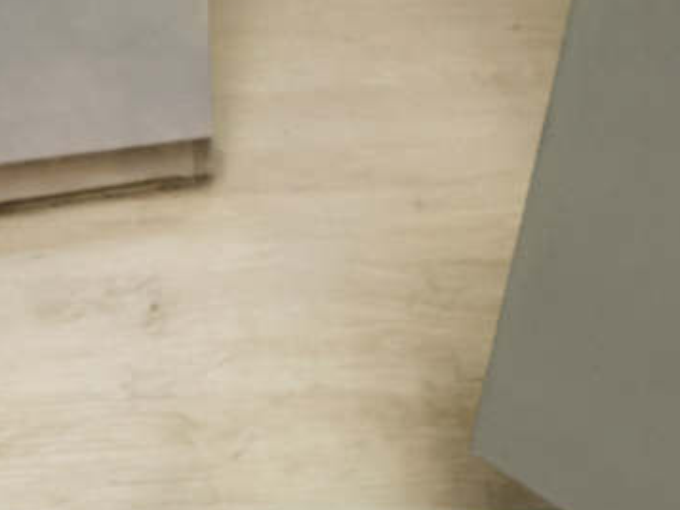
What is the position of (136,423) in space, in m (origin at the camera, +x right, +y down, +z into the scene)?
(-0.089, 0.074, 0.425)

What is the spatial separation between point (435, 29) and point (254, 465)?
1.249 feet

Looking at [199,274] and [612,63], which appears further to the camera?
[199,274]

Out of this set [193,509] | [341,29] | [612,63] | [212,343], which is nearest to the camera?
[612,63]

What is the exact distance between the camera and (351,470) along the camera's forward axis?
41.3 centimetres

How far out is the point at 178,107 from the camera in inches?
19.03

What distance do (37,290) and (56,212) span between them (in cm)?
5.9

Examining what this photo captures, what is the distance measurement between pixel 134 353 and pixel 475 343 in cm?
16.2

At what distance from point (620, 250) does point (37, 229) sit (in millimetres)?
382

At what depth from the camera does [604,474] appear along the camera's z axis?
0.782ft

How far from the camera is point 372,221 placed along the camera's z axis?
52.9 cm

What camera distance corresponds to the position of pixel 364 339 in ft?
1.532

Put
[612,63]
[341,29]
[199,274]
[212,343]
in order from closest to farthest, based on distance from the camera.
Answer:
[612,63] < [212,343] < [199,274] < [341,29]

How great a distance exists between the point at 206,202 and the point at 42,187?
88 millimetres

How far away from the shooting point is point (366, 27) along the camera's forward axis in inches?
26.72

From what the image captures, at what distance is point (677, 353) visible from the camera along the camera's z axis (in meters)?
0.203

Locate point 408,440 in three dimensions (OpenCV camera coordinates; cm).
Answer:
(3.0, 8.1, 42.6)

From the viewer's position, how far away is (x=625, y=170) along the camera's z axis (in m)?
0.186

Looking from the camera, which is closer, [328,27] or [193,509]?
[193,509]

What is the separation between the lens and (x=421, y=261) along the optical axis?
20.01 inches

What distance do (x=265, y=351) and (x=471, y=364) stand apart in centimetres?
9.7

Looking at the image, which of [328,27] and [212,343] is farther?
[328,27]

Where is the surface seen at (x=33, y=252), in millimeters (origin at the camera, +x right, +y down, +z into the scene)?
(-159, -2, 499)
